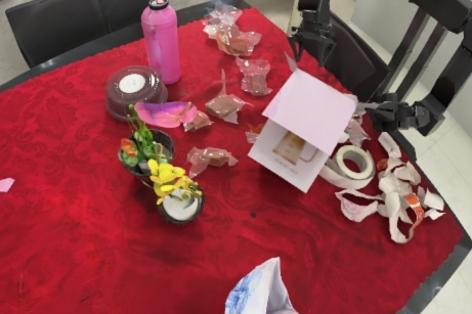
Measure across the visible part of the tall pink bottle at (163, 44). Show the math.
Actual span ≈ 9.7 cm
Edges: (146, 46), (178, 43)
Span in pixels = √((178 − 146)² + (46 − 43)²) = 32 px
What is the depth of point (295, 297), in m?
0.713
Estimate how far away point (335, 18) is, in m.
1.068
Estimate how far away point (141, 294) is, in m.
0.723
